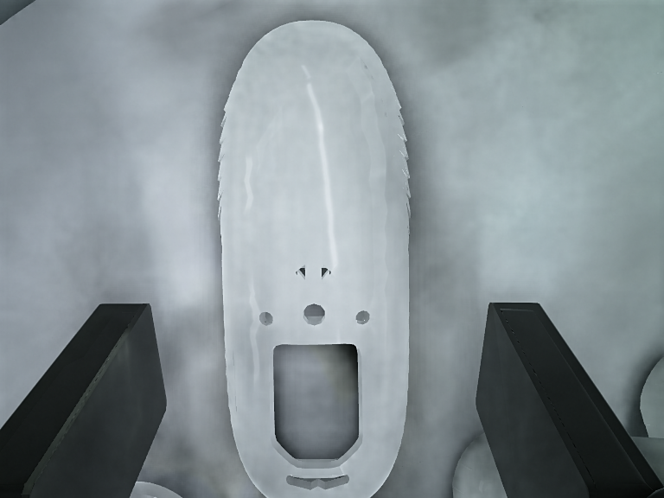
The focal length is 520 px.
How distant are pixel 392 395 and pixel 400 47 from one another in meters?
0.065

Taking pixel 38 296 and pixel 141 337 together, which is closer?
pixel 141 337

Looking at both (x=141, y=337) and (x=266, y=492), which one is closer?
(x=141, y=337)

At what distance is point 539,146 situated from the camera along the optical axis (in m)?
0.096

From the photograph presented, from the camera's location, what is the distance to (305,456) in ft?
0.381

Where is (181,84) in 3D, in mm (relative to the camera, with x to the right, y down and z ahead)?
(-30, -32, 103)

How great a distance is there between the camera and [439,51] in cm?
9.7

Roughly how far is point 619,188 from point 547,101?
0.021 m

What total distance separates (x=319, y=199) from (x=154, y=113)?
42 mm

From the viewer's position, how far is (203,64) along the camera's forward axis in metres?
0.102

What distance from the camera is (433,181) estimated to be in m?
0.100

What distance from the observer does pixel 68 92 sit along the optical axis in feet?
0.335

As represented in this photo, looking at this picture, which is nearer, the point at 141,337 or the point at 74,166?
the point at 141,337

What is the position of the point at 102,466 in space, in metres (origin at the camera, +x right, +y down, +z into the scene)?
(-0.030, 0.028, 0.068)

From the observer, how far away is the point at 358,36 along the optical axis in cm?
9.2

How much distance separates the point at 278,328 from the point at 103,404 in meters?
0.032

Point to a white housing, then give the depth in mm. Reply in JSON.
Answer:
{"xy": [287, 143], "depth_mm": 86}

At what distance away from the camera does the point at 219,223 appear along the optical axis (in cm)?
10.9
